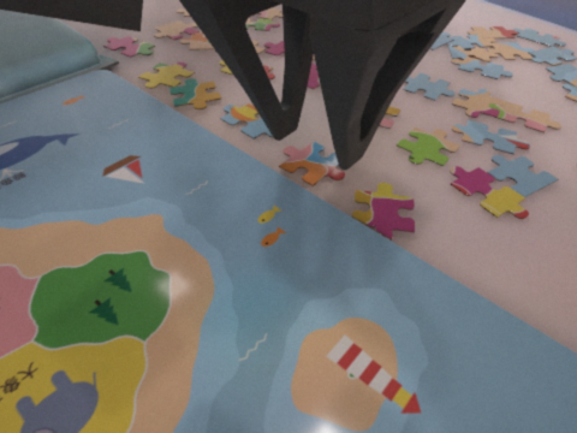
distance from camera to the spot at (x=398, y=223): 6.7 inches
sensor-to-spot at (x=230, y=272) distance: 6.0 inches
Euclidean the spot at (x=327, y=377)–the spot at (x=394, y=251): 2.3 inches
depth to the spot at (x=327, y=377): 4.9 inches
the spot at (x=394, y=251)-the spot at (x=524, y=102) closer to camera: the spot at (x=394, y=251)
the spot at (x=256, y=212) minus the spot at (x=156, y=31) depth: -5.4 inches
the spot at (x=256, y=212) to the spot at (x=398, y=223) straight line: 2.4 inches
